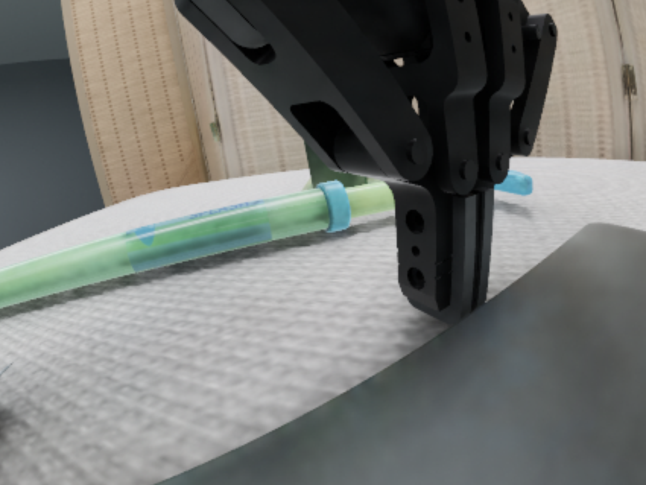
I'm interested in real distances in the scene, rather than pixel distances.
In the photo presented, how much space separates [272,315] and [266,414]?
0.172ft

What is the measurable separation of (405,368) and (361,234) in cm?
14.6

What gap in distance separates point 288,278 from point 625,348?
5.18 inches

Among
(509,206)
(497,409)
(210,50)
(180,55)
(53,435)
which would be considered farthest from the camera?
(180,55)

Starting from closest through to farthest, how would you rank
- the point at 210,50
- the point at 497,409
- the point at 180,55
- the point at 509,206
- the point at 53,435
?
the point at 497,409, the point at 53,435, the point at 509,206, the point at 210,50, the point at 180,55

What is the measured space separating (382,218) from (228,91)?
2.107 ft

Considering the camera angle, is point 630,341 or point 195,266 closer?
point 630,341

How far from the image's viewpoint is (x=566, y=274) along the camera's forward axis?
0.096m

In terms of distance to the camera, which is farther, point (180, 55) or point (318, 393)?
point (180, 55)

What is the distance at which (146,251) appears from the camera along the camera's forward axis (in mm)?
186

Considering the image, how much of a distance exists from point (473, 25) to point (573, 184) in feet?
0.931

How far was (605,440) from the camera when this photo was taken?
0.133ft

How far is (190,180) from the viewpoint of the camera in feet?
4.119

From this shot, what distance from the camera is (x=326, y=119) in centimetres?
8.2

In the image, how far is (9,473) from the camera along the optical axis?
0.058m

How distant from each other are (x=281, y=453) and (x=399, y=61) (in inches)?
39.36

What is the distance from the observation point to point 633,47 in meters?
0.409

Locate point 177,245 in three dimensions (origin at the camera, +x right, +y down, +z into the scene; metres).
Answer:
(-0.077, 0.001, 0.190)

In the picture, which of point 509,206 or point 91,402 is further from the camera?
point 509,206

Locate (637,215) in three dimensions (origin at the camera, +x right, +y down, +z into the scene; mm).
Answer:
(202, -22, 185)

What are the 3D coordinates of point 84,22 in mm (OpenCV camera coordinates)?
(-814, -813, 999)

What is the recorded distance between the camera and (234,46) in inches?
2.53

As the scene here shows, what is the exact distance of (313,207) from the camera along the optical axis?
208 millimetres
